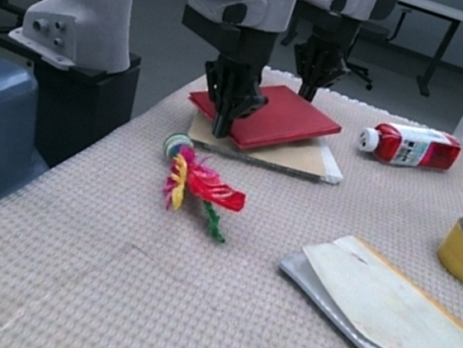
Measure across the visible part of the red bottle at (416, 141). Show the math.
Real span ≈ 7.0 cm
Edges: (413, 165), (419, 128)
Apparent span = √((419 - 413)² + (165 - 128)²) = 37 px
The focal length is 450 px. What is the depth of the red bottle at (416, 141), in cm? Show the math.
Distance = focal length × real span / apparent span = 450 × 7.0 / 37 = 85.1 cm
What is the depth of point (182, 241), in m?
0.486
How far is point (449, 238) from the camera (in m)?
0.574
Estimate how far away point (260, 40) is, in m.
0.558
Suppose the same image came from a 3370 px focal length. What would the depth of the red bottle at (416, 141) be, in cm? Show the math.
Distance = focal length × real span / apparent span = 3370 × 7.0 / 37 = 637.6 cm
